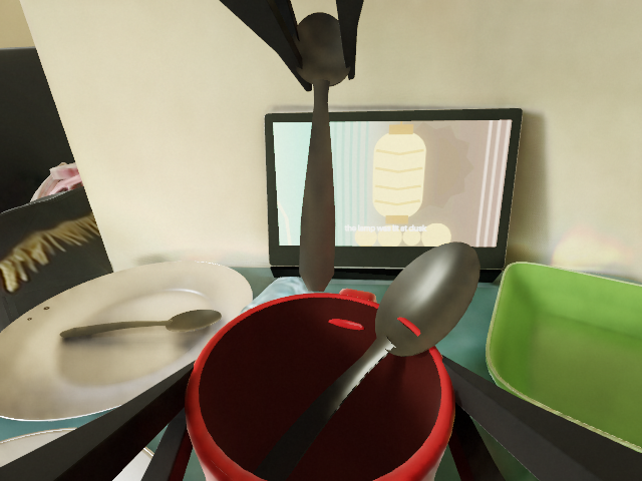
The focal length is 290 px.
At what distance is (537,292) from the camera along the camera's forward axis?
0.314m

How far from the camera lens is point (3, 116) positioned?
0.714 metres

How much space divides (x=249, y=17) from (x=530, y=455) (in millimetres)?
166

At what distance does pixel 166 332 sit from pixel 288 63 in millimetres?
263

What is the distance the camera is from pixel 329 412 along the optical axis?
119 millimetres

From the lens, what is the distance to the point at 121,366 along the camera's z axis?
246 mm

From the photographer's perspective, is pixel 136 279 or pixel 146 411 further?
pixel 136 279

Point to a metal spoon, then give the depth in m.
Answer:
(330, 63), 0.160 m

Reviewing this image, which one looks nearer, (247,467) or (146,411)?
(146,411)

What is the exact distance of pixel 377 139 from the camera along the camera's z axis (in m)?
0.319

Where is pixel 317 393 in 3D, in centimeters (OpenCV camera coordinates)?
(-0.2, 8.3, 15.9)

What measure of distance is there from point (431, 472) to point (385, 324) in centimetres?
5.6

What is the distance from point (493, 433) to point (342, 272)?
11.27 inches

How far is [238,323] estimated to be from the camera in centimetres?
12.1

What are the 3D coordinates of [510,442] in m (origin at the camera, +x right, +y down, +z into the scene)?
(0.043, 0.046, 0.067)

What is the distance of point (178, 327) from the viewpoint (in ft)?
0.919

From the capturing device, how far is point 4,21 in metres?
0.877

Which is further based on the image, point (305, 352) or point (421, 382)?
point (305, 352)
